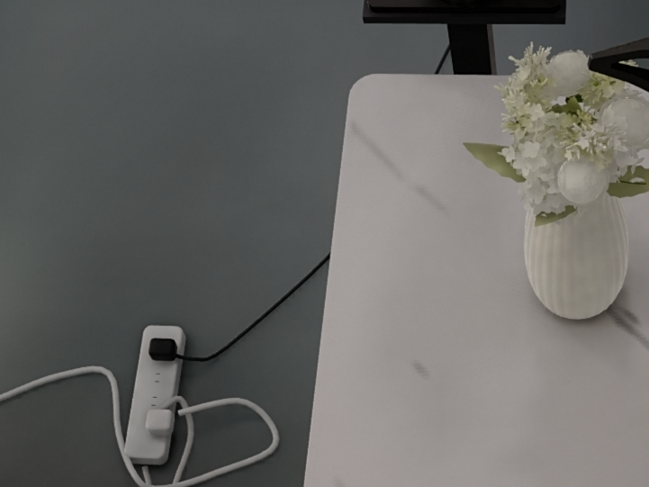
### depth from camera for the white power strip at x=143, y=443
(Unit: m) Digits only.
2.3

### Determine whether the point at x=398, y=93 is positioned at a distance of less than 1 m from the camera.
no

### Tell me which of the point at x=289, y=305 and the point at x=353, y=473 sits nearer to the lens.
point at x=353, y=473

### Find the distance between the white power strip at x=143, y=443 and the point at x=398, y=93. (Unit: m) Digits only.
0.8

